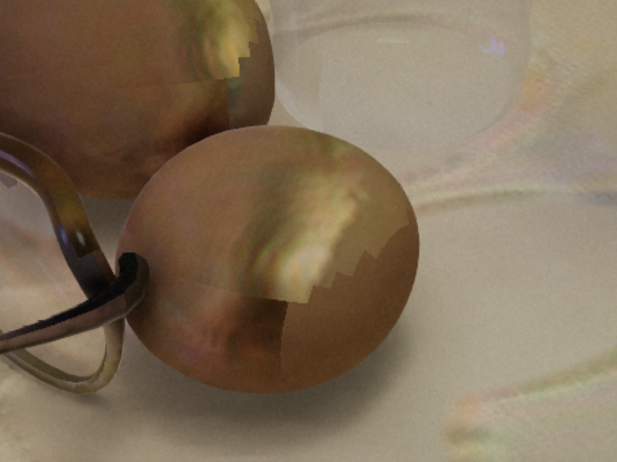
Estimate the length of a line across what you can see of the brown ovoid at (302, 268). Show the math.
Actual size: about 5.4 cm
Edge pixels: (123, 223), (409, 295)
Size in the image = sqrt((409 - 123)^2 + (295 - 223)^2) = 295 px
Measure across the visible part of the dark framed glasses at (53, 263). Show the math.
Actual size: about 4.3 cm
Edge pixels: (53, 161), (53, 387)
Size in the image = 387 - 161 = 226 px
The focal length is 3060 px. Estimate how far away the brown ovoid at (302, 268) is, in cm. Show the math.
Depth = focal length * actual size / size in the image = 3060 * 5.4 / 295 = 56.0 cm
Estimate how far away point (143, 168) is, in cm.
59.4
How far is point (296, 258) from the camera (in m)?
0.542
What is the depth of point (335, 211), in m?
0.549
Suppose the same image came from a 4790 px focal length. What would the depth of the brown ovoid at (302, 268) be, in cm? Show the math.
Depth = focal length * actual size / size in the image = 4790 * 5.4 / 295 = 87.7 cm
